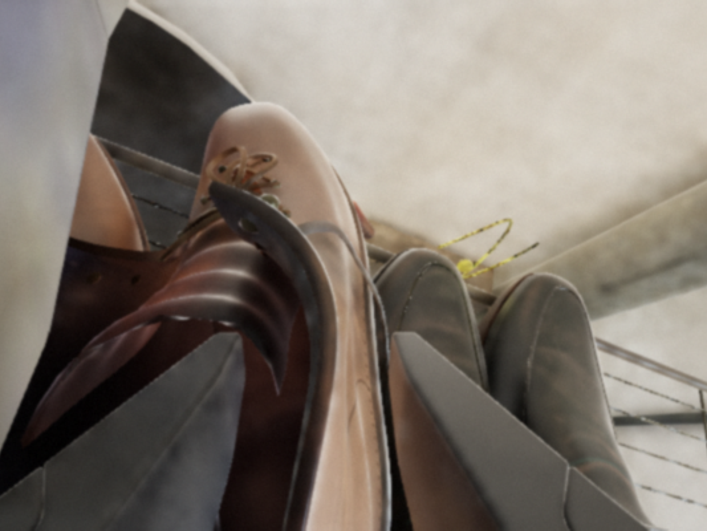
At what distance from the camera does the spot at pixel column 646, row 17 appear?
It's about 39.1 cm away.

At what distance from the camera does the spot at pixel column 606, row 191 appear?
It's about 58.9 cm away.

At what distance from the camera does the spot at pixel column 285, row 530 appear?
It's about 6.4 cm away.

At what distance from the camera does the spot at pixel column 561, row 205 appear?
It's about 62.8 cm away.

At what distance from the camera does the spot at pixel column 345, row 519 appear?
It's about 12.5 cm away.

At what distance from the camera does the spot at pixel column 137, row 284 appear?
It's about 13.4 cm away.

